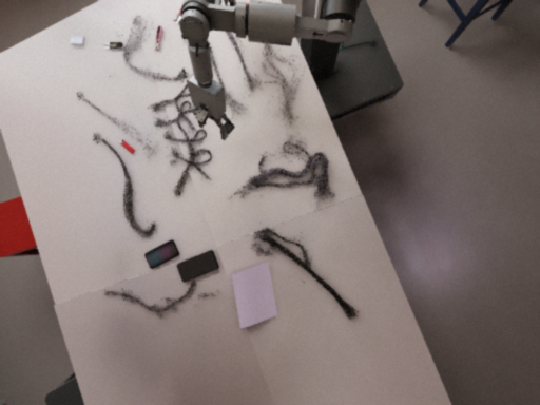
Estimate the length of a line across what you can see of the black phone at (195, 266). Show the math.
Physical size ≈ 16.1 cm
Endpoints: (179, 273), (215, 258)
Size in the image = √((215 - 179)² + (273 - 258)²) = 39 px
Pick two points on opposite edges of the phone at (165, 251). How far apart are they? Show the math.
Physical size ≈ 13.8 cm
Endpoints: (147, 261), (177, 246)
Size in the image = √((177 - 147)² + (261 - 246)²) = 34 px
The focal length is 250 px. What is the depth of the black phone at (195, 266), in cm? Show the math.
Distance from the camera = focal length · physical size / size in the image = 250 · 16.1 / 39 = 103.2 cm
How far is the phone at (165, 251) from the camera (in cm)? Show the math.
Distance from the camera = focal length · physical size / size in the image = 250 · 13.8 / 34 = 101.5 cm
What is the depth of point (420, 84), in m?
1.639
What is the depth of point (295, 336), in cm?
93.3
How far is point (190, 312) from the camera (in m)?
0.986
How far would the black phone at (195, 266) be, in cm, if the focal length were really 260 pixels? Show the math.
Distance from the camera = focal length · physical size / size in the image = 260 · 16.1 / 39 = 107.3 cm
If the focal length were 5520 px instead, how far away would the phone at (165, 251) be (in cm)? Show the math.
Distance from the camera = focal length · physical size / size in the image = 5520 · 13.8 / 34 = 2240.5 cm
